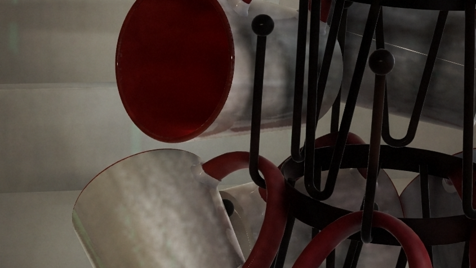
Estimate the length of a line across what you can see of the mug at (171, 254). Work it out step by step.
True size ~ 11.1 cm
Endpoints: (86, 254), (276, 254)
Apparent size = 276 - 86 = 190 px
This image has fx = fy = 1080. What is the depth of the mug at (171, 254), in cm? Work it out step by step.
Distance = focal length * true size / apparent size = 1080 * 11.1 / 190 = 63.1 cm
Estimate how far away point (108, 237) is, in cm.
60.2
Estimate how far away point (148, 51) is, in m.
0.630
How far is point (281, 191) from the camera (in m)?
0.587
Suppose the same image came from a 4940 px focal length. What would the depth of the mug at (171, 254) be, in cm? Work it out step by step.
Distance = focal length * true size / apparent size = 4940 * 11.1 / 190 = 288.6 cm
